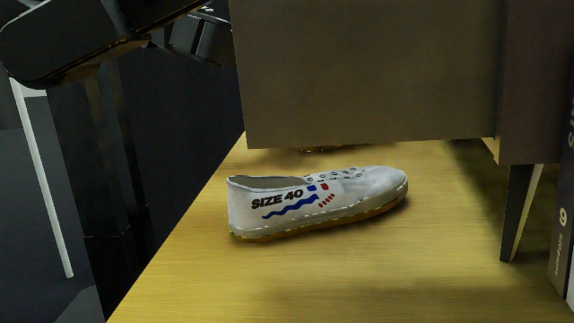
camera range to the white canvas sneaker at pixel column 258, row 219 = 58 centimetres.
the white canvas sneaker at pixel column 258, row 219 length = 23 centimetres.
